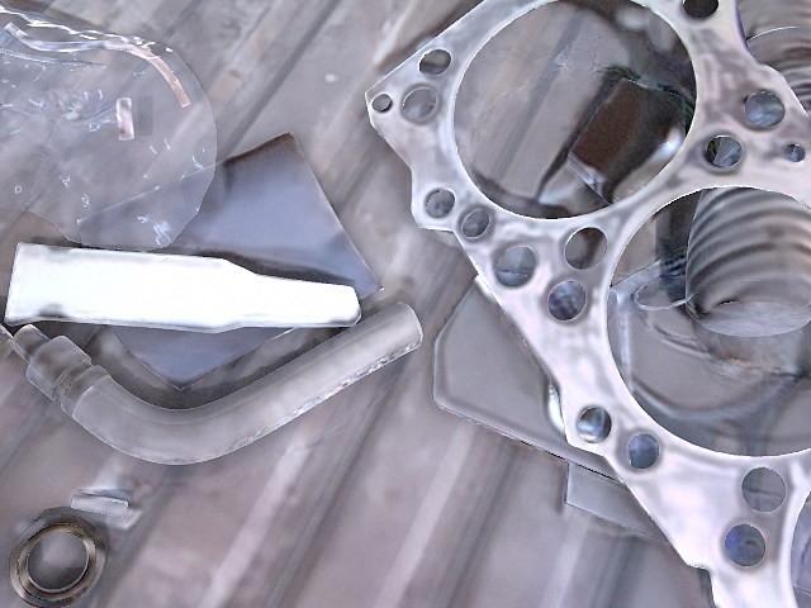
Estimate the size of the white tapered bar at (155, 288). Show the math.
Real span ~ 19.1 cm
Edge pixels: (10, 284), (356, 295)
Span in the image = sqrt((356 - 10)**2 + (295 - 284)**2) = 346 px
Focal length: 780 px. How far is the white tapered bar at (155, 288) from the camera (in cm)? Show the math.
Distance from the camera = focal length * real span / span in the image = 780 * 19.1 / 346 = 43.1 cm
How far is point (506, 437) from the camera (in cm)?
46.8
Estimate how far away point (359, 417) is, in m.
0.460
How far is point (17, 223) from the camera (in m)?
0.467
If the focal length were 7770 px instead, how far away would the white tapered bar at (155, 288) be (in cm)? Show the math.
Distance from the camera = focal length * real span / span in the image = 7770 * 19.1 / 346 = 428.9 cm
